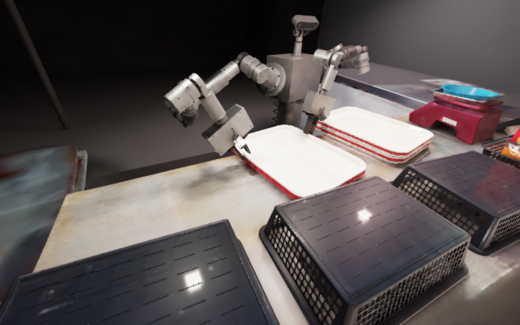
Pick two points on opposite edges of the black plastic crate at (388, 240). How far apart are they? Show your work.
Physical size ≈ 38.3 cm
Edges: (284, 281), (460, 228)
Size in pixels = sqrt((460 - 284)^2 + (281 - 228)^2) = 184 px
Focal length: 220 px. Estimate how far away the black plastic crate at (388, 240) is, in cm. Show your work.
Depth = focal length * physical size / size in pixels = 220 * 38.3 / 184 = 45.8 cm
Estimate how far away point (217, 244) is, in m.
0.40
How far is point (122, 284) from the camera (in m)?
0.33
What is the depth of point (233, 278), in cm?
34.6
